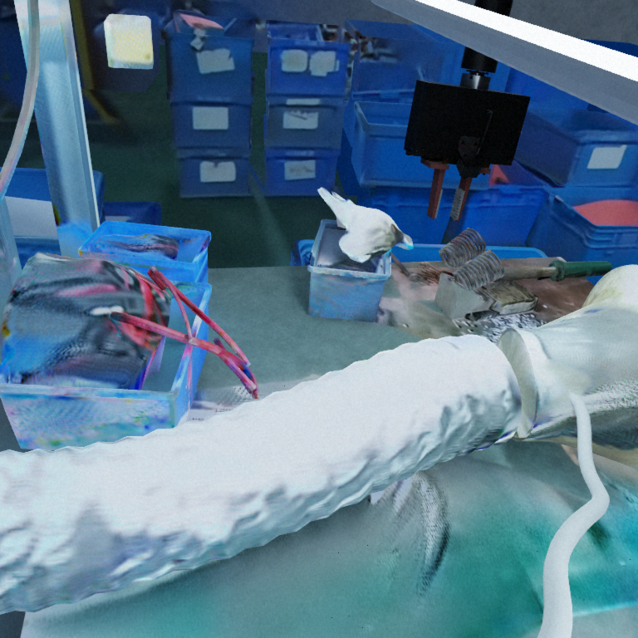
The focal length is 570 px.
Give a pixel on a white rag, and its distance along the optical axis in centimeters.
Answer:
(373, 232), 71.5 centimeters

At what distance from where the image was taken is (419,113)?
0.721 metres

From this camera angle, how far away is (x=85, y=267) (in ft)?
1.778

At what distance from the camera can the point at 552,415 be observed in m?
0.473

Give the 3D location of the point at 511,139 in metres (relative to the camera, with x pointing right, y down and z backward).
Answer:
(0.250, -0.234, -0.747)

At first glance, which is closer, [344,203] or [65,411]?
[65,411]

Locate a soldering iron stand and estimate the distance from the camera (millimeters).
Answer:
(506, 294), 788 millimeters

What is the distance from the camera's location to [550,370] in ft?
1.554

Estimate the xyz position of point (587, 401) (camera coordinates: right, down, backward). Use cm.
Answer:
(21.9, 6.7, -46.8)

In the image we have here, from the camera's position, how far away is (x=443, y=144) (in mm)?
733

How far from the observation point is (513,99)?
0.724m

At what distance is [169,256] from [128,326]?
13.3 cm

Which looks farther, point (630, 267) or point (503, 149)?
point (503, 149)

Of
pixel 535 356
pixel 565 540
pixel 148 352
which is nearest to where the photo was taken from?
pixel 565 540

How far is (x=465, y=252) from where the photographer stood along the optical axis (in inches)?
30.59

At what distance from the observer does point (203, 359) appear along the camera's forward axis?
2.074ft

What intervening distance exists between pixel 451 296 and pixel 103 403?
45.3 cm

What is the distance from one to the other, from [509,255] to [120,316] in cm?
108.0

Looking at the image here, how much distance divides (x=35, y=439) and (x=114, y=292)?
0.147 meters
